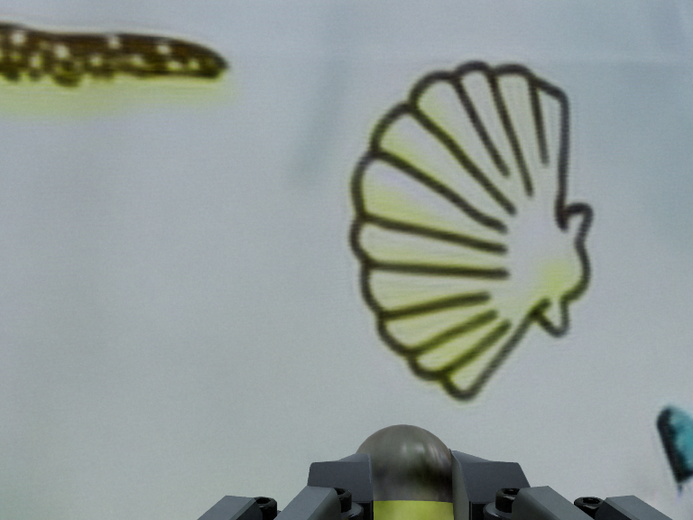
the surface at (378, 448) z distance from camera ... 216mm.
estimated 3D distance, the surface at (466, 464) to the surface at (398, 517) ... 24mm.
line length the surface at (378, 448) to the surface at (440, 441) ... 16mm.
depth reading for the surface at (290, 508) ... 143mm.
